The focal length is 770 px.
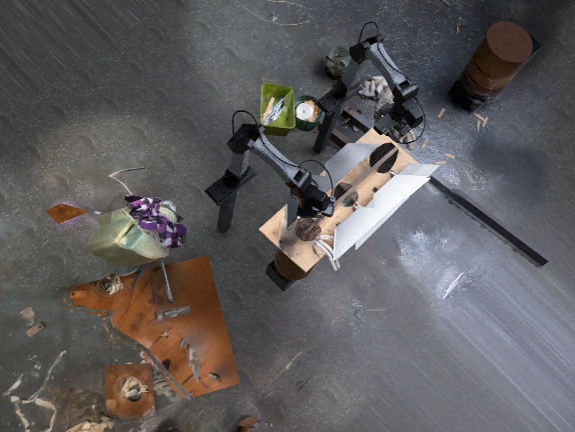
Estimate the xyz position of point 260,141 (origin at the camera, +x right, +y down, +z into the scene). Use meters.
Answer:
(-0.093, -0.253, 2.615)

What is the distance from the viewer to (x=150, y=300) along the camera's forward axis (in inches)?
130.63

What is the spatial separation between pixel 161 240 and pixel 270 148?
85.7 centimetres

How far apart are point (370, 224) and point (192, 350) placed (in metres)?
0.942

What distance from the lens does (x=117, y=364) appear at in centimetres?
320.4

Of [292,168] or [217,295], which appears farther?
[217,295]

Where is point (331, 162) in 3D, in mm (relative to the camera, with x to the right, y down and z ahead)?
(181, -218, 3133)

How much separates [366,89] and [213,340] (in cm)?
148.2

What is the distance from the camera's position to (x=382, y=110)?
296.2 centimetres

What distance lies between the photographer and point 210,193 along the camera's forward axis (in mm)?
2991

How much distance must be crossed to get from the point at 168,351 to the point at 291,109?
1.270 m

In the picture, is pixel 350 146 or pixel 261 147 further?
pixel 350 146

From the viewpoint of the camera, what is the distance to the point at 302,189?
2.661m

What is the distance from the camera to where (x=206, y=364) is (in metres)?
3.253

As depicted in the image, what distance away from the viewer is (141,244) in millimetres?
3160

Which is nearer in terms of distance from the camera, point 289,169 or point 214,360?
point 289,169

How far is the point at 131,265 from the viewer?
3.276m

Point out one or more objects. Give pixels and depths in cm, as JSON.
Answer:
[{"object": "purple checked cloth", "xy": [151, 210], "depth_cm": 324.7}, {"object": "orange-brown sheet", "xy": [183, 342], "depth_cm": 327.4}, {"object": "pale green container", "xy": [128, 240], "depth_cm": 312.0}]
